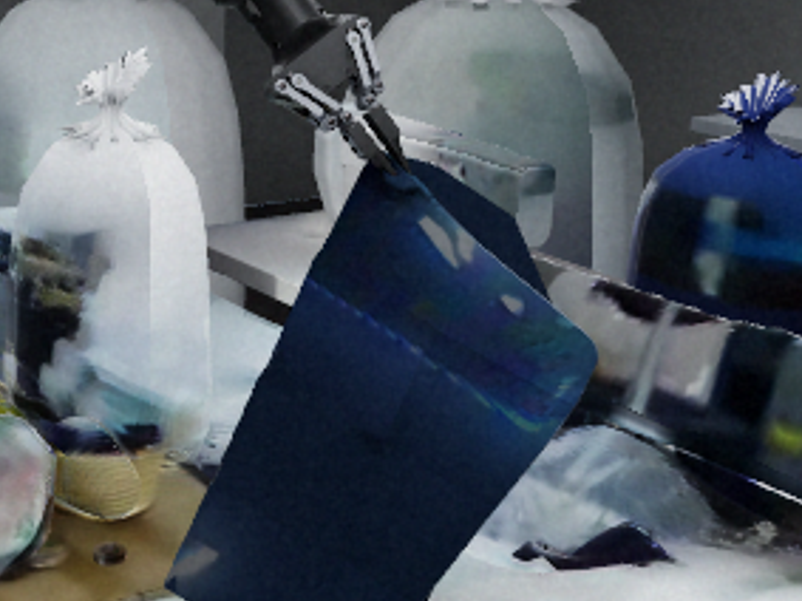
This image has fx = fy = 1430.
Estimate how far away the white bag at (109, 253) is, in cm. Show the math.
True size: about 22.1 cm
Edges: (12, 253), (206, 253)
Size in pixels = 206 - 12 = 194 px
Depth = focal length * true size / size in pixels = 1430 * 22.1 / 194 = 162.9 cm
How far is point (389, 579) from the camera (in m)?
1.097
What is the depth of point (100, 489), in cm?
140.7
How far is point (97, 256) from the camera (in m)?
1.557
